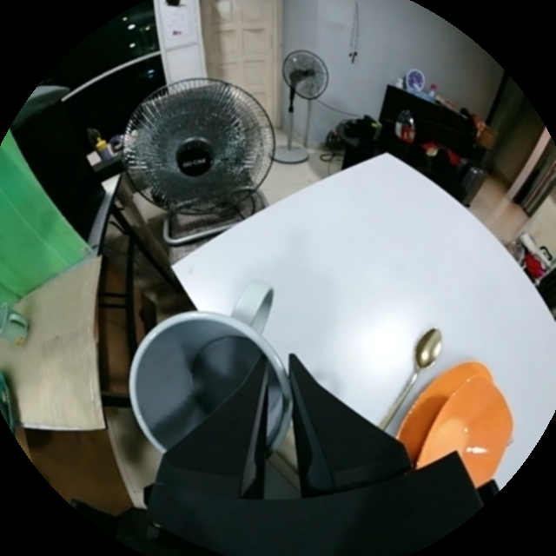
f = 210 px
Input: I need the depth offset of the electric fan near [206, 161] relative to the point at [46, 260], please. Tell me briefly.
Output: 253 mm.
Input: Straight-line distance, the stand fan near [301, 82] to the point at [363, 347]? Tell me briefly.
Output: They're about 1839 mm apart.
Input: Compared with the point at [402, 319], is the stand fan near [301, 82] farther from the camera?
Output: yes
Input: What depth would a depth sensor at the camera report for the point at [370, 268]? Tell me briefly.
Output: About 333 mm from the camera.
